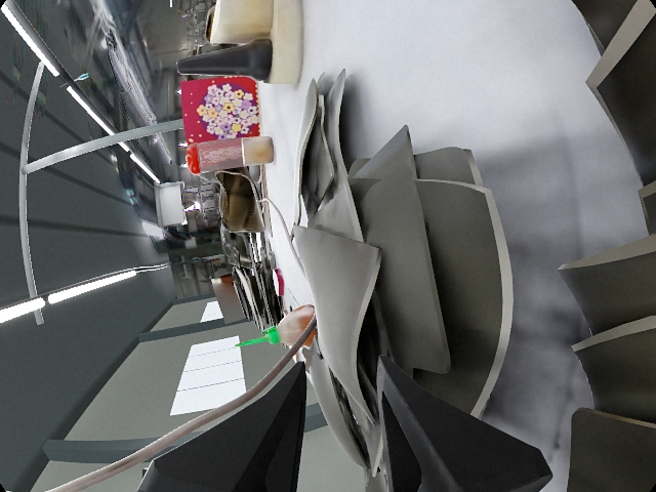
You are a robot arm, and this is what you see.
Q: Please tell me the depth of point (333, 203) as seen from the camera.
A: Around 7.7 inches.
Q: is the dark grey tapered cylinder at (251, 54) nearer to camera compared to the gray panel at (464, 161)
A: nope
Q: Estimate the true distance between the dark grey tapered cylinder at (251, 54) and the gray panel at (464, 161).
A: Estimated: 13.7 inches.
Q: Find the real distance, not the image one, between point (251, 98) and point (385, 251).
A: ~26.7 inches
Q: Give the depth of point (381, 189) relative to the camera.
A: Point (381, 189) sits about 5.7 inches away.
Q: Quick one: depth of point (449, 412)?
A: I'd say 2.1 inches.
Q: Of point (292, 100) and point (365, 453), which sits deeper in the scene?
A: Probably point (292, 100).
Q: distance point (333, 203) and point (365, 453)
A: They're about 9.5 inches apart.
